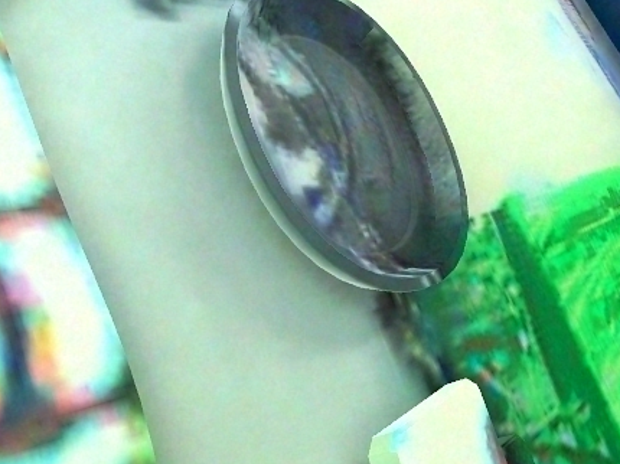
Give the depth of the shallow round grey shell @ 352,180 relative to the camera. (in inches)
around 3.9 in

From where the camera is, is the surface at 369,238 the more distant one compared to the surface at 72,445?
yes

The surface at 428,402 is further than the surface at 113,340 by how much in inches?
around 0.8 in

Measure the surface at 113,340 to the shallow round grey shell @ 352,180, straight line. (in inches)
around 2.0 in

What is the distance between the camera and the surface at 228,85 in inches?
around 3.3 in

What depth would a depth sensor at the camera report for the surface at 0,461 in inches?
around 1.9 in

Find the real distance, not the image one, between the surface at 258,23 and the surface at 0,461. (in inches)
around 2.8 in

